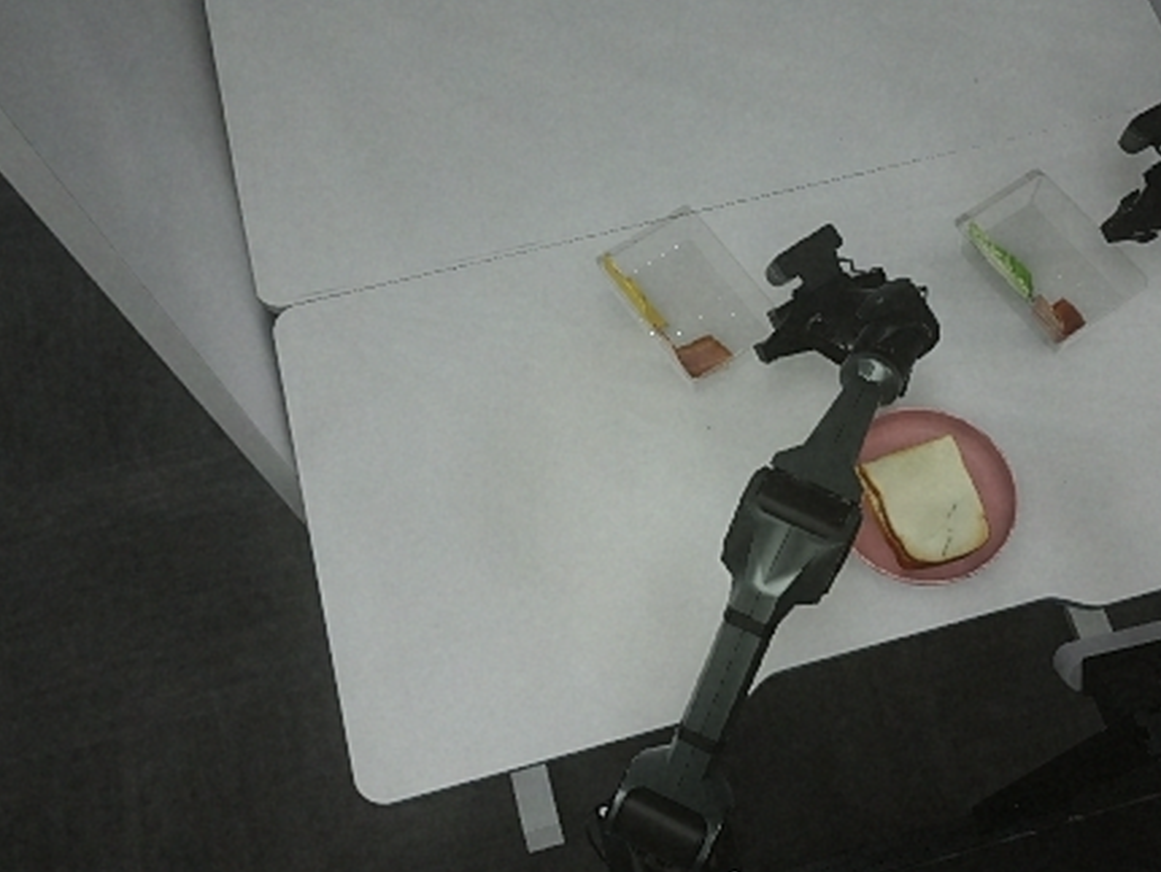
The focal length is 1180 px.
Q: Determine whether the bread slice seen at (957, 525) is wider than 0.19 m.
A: No.
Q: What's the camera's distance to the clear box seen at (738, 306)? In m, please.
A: Approx. 1.39 m.
